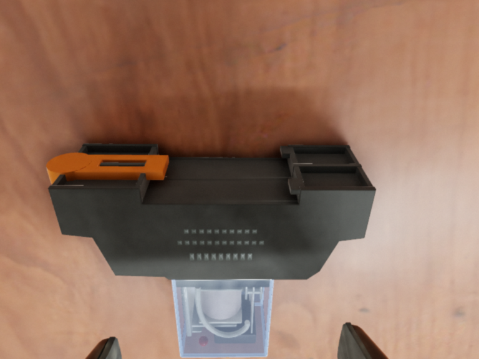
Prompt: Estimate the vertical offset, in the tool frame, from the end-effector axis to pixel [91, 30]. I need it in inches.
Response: You'd move 2.9 in up.

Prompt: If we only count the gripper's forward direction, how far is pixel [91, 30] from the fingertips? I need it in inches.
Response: Pixel [91, 30]: 1.3 in.

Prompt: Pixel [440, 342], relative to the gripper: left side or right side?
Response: The answer is right.

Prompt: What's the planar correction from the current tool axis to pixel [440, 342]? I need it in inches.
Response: Shift 3.2 in right and 1.6 in down.

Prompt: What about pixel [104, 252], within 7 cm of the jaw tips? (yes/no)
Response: Yes.

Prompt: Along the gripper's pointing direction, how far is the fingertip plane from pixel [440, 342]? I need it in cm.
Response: Estimated 3.2 cm.

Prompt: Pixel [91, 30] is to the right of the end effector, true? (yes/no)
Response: No.

